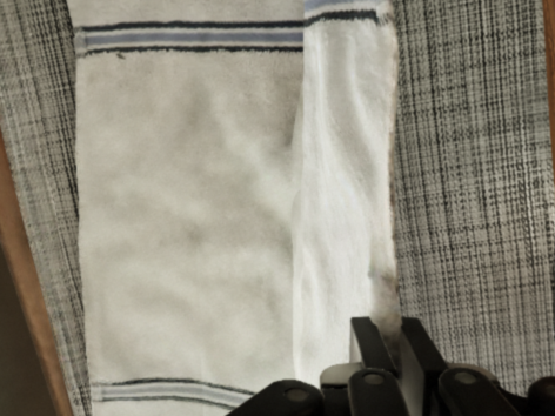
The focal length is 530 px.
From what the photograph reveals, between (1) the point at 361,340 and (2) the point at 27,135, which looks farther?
(2) the point at 27,135

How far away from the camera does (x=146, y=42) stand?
314 millimetres

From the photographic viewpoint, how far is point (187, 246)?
1.094 feet

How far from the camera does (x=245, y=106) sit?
0.302 metres

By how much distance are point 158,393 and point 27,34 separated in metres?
0.240

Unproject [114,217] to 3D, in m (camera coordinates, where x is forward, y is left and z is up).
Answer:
(0.330, 0.101, -0.006)

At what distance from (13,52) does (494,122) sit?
29.0 centimetres

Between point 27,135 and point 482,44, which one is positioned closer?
point 482,44

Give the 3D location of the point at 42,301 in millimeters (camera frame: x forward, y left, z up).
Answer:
(355, 156, -63)

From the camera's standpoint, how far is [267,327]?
33.7 centimetres

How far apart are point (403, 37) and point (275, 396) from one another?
251mm

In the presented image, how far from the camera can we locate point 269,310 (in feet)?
1.097

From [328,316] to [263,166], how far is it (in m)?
0.124

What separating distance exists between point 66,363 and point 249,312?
132mm

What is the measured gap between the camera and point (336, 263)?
208 mm

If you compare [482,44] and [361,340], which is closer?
[361,340]

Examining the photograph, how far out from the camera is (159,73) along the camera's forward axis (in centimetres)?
31.4

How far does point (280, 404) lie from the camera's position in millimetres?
111

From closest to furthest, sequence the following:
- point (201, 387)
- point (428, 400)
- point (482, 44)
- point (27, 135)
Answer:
point (428, 400), point (482, 44), point (27, 135), point (201, 387)

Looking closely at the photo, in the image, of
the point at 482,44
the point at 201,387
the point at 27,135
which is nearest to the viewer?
the point at 482,44

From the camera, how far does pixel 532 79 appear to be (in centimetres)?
30.5

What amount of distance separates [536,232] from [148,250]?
23.9 cm

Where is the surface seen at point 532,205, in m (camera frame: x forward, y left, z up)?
(0.319, -0.154, 0.002)
